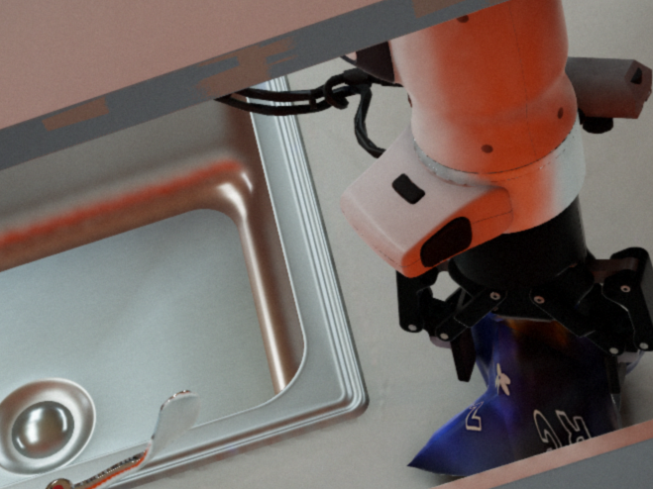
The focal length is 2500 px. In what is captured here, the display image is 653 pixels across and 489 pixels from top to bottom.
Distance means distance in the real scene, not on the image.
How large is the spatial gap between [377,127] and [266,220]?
14.5cm

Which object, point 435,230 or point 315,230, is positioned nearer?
point 435,230

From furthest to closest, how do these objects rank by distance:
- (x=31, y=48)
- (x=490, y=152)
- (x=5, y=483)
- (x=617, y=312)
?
(x=5, y=483)
(x=617, y=312)
(x=490, y=152)
(x=31, y=48)

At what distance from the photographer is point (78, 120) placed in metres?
1.09

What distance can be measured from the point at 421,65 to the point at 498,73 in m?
0.04

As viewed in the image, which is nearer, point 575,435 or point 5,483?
point 575,435

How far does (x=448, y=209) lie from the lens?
1298 millimetres

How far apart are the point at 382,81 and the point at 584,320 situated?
0.591 feet

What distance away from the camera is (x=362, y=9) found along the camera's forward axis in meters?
1.05

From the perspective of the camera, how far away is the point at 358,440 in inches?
60.11

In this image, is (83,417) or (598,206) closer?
(598,206)

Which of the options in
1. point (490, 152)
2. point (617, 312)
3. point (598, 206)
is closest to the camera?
point (490, 152)

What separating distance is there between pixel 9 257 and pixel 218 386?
0.691ft

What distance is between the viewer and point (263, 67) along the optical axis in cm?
108.2

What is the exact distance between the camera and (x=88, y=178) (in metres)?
1.81

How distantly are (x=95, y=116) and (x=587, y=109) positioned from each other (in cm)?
38.5

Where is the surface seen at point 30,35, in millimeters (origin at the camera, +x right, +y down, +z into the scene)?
(-129, -91, 1091)

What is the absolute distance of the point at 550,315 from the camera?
1.41 metres

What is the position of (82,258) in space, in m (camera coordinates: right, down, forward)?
(-0.176, 0.010, 1.808)

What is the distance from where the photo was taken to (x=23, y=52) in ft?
3.57

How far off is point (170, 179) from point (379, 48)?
0.54m

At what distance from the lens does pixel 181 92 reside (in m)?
1.07

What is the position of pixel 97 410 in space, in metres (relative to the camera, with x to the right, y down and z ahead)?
(-0.158, 0.115, 1.730)
